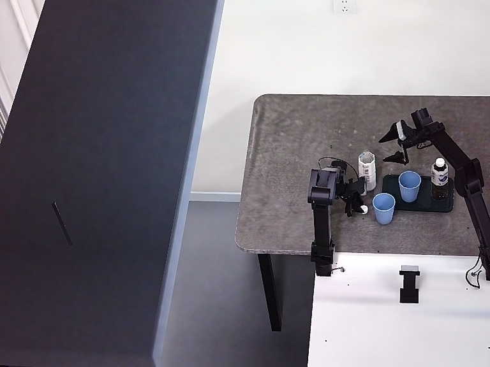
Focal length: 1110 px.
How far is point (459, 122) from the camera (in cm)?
437.2
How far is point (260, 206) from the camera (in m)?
4.236
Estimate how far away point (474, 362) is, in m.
3.731
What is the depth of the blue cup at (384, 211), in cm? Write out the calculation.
True size ~ 11.9 cm
Opposite edges: (384, 193), (384, 224)
Size in the image = 224 - 193 = 31 px
Depth = focal length * true size / size in the image = 1110 * 11.9 / 31 = 426.1 cm
